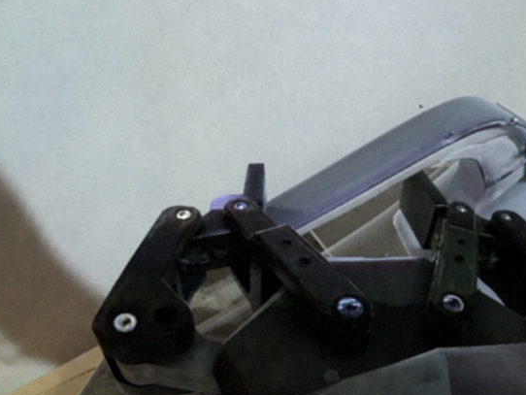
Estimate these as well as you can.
Input: Out of the spot at pixel column 22, row 65 and the spot at pixel column 208, row 205, which is closer to the end effector?
a) the spot at pixel column 22, row 65
b) the spot at pixel column 208, row 205
Output: b
Input: Robot, how far forward along the approach axis is the spot at pixel column 490, row 95 from your fingertips?
a) 0.065 metres
b) 0.044 metres
c) 0.142 metres
d) 0.096 metres
Output: d
Input: Right or left: which way to slide the gripper toward the spot at pixel column 490, row 95?
a) right
b) left
Output: a
